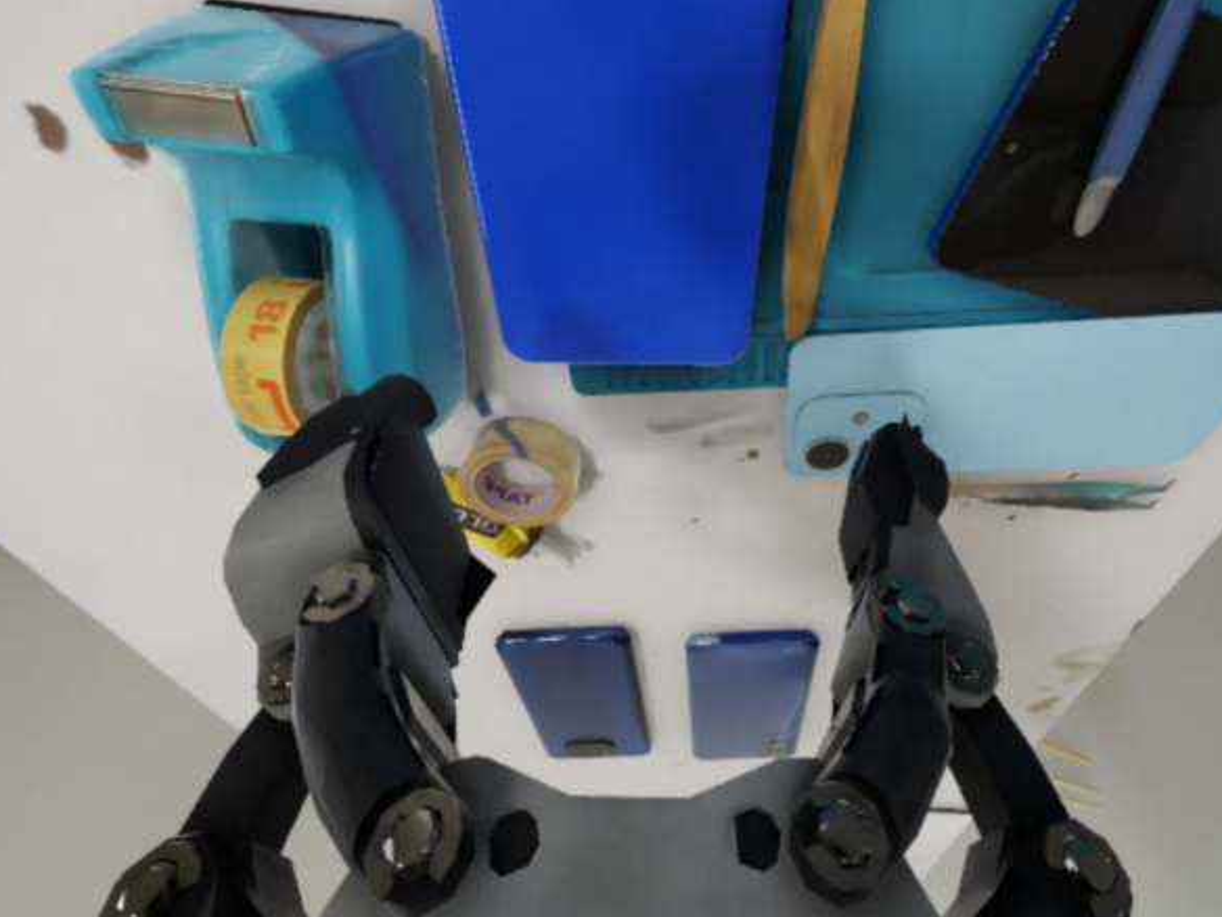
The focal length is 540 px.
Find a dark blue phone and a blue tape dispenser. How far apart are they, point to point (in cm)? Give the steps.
Dark blue phone: pixel (745, 706), depth: about 34.5 cm
Blue tape dispenser: pixel (306, 275), depth: about 15.8 cm
Gap in the image plane: about 27.8 cm
Depth gap = 34.5 - 15.8 = 18.7 cm
Straight-line distance = sqrt(gap in the image plane^2 + depth gap^2) = sqrt(27.8^2 + 18.7^2) = 33.5 cm
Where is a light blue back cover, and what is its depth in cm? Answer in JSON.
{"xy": [1068, 371], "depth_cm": 19.1}
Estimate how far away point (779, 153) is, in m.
0.15
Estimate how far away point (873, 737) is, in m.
0.06
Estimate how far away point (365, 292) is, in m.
0.13
